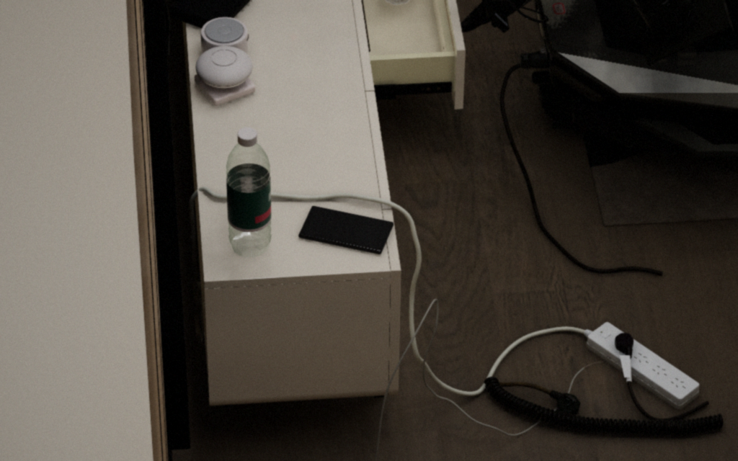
Would the white power strip at (651,364) be more than 3 m from the camera in this shot?
Answer:
Yes
Estimate how far from the lens the black smartphone at (329,223) is. Roughly is fine. Tell me briefly.
Answer:
4.5 m from the camera.
Need depth of the clear water bottle at (254,186) from the camera. Roughly is fine. Tell me briefly.
Answer:
I'd estimate 4.3 m.
Work out how far the black plug at (622,341) is from the camera's viewpoint. Roughly is fine. Tell me briefly.
Answer:
Roughly 4.9 m.
How much more remote from the camera is the spot at pixel (638,178) than the spot at pixel (396,336)? Roughly is fine. Tell me briefly.
Answer:
The spot at pixel (638,178) sits 0.7 m further back.
Need depth of the spot at pixel (545,359) from the camera. Roughly is fine. Tell me briefly.
Answer:
Estimated at 4.9 m.
If I'm looking through this camera, how far away is the spot at pixel (605,149)? Roughly is fine. Tell me briefly.
Answer:
The depth is 5.3 m.
Report the depth value at the spot at pixel (713,227). Roughly is fine. Tell me briefly.
Answer:
I'd estimate 5.1 m.
